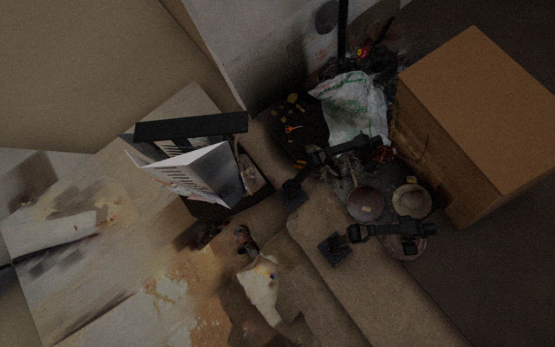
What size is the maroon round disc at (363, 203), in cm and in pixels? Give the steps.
Actual size ≈ 20.3 cm
Edge pixels: (346, 203), (384, 203)
Size in the image = 384 - 346 = 38 px
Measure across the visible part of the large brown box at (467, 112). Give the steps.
Actual size ≈ 73.9 cm
Edge pixels: (424, 56), (528, 190)
Size in the image = √((528 - 424)² + (190 - 56)²) = 170 px
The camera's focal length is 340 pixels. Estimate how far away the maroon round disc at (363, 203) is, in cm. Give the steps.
Depth = focal length · actual size / size in the image = 340 · 20.3 / 38 = 181.6 cm
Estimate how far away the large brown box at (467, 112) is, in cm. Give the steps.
Depth = focal length · actual size / size in the image = 340 · 73.9 / 170 = 147.8 cm
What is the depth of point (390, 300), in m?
1.78
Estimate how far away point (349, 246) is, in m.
1.86
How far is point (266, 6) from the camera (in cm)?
162.4
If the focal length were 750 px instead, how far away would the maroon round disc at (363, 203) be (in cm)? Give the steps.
Depth = focal length · actual size / size in the image = 750 · 20.3 / 38 = 400.7 cm
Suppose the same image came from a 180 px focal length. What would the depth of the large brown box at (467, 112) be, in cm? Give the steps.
Depth = focal length · actual size / size in the image = 180 · 73.9 / 170 = 78.2 cm
